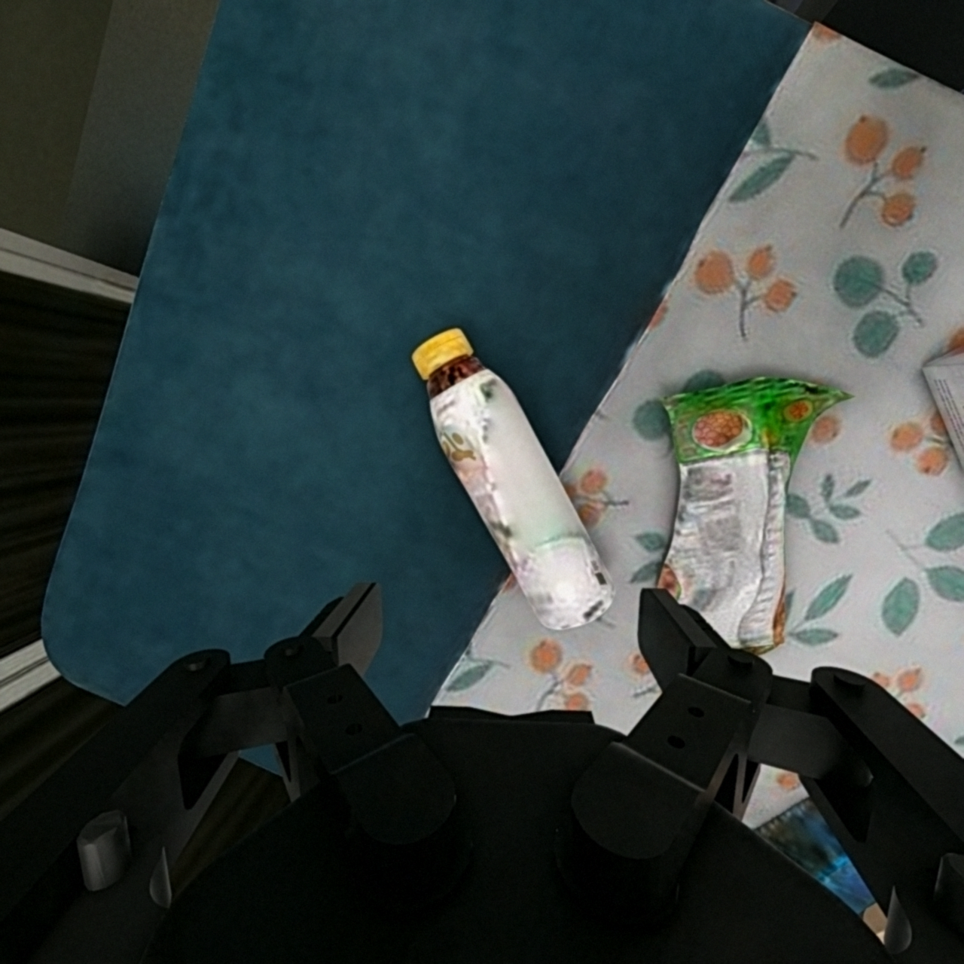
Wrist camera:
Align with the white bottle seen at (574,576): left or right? Right, judging by the image.
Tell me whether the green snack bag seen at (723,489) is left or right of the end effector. Right, I think.
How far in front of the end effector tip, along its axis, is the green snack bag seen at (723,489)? 0.169 m more.
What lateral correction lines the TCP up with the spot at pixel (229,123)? It's 0.201 m to the left.
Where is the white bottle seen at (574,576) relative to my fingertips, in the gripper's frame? Move the gripper 0.045 m to the right, 0.044 m down and 0.134 m forward.
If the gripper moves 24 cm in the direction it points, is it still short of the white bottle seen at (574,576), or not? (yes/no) No
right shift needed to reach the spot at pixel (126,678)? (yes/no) No
